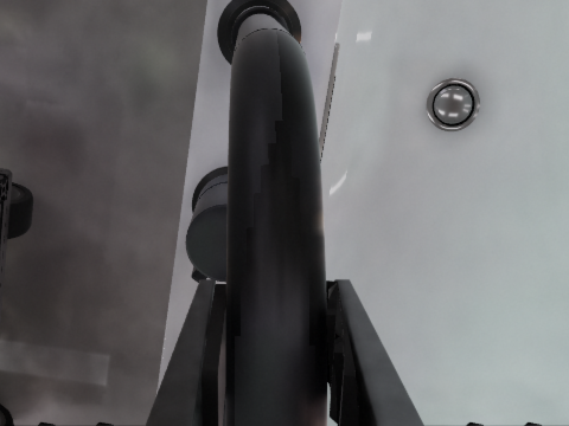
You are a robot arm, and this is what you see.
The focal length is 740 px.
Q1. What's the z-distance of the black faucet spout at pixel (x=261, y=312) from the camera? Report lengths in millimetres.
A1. 158 millimetres.

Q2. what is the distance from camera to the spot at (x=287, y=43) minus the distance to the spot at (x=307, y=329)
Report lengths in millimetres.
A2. 49 millimetres.

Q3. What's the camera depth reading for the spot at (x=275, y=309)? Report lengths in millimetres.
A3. 157 millimetres.

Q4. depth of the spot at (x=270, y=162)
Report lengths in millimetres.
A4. 169 millimetres.

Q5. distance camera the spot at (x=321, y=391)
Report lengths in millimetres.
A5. 161 millimetres.

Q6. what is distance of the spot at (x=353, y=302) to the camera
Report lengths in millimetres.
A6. 166 millimetres.

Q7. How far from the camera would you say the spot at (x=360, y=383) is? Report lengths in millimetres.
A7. 135 millimetres.

